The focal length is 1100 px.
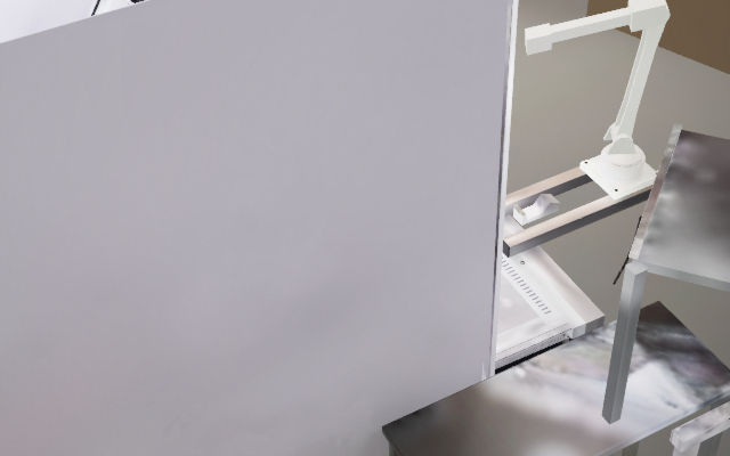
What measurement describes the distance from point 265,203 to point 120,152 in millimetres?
240

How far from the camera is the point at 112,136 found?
1348mm

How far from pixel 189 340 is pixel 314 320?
20.7 centimetres

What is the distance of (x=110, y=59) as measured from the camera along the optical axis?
4.209 feet

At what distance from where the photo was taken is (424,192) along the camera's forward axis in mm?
1664

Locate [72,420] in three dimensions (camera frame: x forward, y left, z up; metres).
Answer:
(1.617, 0.431, -0.283)

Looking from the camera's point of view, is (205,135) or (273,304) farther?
(273,304)

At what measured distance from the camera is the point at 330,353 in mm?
1797

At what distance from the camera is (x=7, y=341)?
1.47 metres

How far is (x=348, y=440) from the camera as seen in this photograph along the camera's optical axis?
6.464 ft

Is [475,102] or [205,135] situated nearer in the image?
[205,135]

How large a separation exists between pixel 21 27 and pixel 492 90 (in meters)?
1.41

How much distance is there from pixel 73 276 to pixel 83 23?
0.37 metres

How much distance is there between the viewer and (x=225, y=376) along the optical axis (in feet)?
5.62

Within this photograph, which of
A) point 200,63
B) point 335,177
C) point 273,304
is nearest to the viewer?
point 200,63

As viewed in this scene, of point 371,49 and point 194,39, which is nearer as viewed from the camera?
point 194,39

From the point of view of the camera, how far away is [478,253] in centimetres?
181.3

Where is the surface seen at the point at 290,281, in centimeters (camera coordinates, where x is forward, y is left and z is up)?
(164.9, 11.2, -8.0)

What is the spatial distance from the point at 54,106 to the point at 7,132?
0.06 m

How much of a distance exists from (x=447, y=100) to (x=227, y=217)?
1.164 feet

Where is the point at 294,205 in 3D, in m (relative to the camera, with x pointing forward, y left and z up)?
(1.559, 0.100, 0.032)

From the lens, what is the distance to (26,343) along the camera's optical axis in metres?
1.49

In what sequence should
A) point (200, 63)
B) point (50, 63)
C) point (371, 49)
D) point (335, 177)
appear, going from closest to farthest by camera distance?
point (50, 63), point (200, 63), point (371, 49), point (335, 177)
